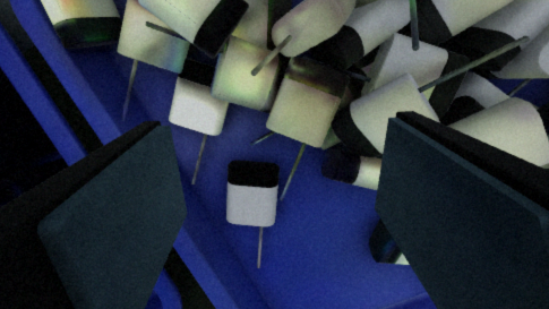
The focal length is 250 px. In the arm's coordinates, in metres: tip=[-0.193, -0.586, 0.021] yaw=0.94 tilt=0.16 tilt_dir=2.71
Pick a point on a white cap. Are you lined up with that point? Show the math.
White cap: at (260, 182)
Going straight down, the gripper lands at: (277, 120)
Error right in the image: about -0.013 m
Error up in the image: about -0.049 m
Image right, in the arm's axes = (cos(yaw), sin(yaw)) = (cos(0.94), sin(0.94)) = (0.590, 0.808)
Image up, in the arm's axes = (-sin(yaw), cos(yaw)) = (-0.808, 0.590)
Move = error right * image right + error up * image up = -0.013 * (0.590, 0.808) + (-0.049) * (-0.808, 0.590) = (0.032, -0.039) m
New position = tip + move = (-0.193, -0.586) + (0.032, -0.039) = (-0.161, -0.625) m
Distance to move = sqrt(0.032^2 + (-0.039)^2) = 0.050 m
Lined up (within 0.02 m)? 0.050 >= 0.02, so no
